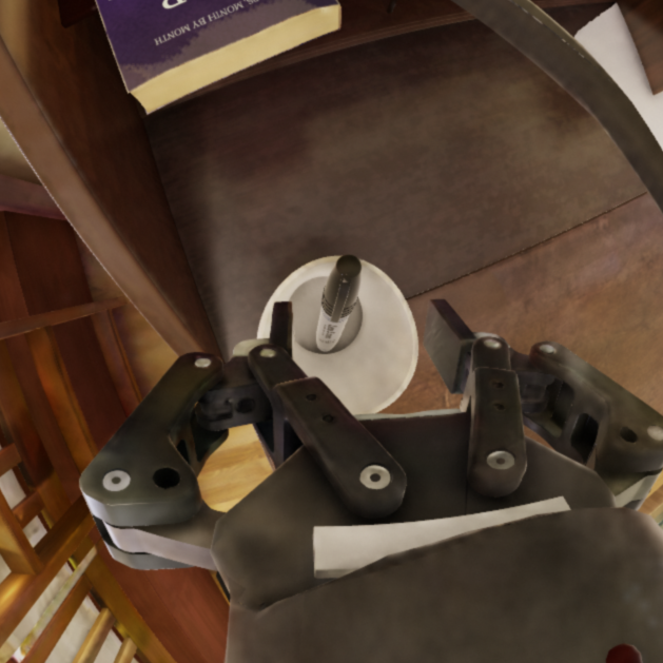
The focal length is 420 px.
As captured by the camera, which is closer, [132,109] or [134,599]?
[132,109]

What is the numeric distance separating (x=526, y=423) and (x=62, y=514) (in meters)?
0.851

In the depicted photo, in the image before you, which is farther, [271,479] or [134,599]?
[134,599]

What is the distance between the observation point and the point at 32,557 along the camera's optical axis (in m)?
0.453

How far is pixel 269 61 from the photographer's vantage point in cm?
29.4

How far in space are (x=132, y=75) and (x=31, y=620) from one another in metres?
0.835

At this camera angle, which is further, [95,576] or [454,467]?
[95,576]

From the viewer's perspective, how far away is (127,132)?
0.824 feet

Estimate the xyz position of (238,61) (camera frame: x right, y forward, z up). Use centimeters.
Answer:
(-4.2, 16.5, 12.5)

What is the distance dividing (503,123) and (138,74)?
1.020 feet

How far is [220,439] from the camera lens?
0.396ft

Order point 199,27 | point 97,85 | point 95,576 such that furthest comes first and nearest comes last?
point 95,576, point 97,85, point 199,27

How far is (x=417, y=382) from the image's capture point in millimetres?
361

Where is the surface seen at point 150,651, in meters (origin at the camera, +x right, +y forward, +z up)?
(-0.377, 0.728, -0.768)

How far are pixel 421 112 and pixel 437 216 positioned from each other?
0.091m

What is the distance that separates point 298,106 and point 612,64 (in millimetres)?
355

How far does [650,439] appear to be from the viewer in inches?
3.25

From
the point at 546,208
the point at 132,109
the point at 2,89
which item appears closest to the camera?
the point at 2,89

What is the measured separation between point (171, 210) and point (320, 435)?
0.287m

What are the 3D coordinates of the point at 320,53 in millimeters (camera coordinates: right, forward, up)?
(-5, 298, 230)

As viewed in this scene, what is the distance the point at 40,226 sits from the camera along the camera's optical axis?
2.864 feet

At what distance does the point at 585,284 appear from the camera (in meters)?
0.362

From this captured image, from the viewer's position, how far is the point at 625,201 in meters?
0.352
